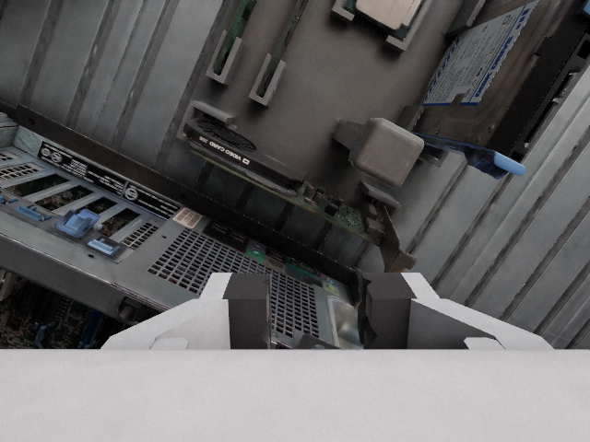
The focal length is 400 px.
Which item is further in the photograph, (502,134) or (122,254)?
(122,254)

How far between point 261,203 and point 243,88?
99mm

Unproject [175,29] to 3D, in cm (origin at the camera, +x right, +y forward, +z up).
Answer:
(-9.6, 32.4, 15.4)

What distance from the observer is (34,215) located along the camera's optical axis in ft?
0.701

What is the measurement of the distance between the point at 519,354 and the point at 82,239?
8.80 inches

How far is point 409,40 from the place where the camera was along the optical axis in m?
0.309

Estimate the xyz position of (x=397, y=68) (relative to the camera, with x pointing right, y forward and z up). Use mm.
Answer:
(84, 326, 124)

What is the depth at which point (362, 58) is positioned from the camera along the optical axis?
12.75 inches

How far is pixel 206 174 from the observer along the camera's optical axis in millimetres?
368

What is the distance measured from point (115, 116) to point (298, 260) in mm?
200

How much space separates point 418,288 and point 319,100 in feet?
0.883

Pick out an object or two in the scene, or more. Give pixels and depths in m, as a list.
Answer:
- ram stick [298, 9]: 0.295 m

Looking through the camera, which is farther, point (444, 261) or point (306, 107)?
point (444, 261)

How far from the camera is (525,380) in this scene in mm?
44

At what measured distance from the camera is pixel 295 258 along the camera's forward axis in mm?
358

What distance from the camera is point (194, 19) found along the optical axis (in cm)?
32.2

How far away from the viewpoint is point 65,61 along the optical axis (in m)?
0.329

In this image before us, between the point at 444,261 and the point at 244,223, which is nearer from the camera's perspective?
the point at 244,223
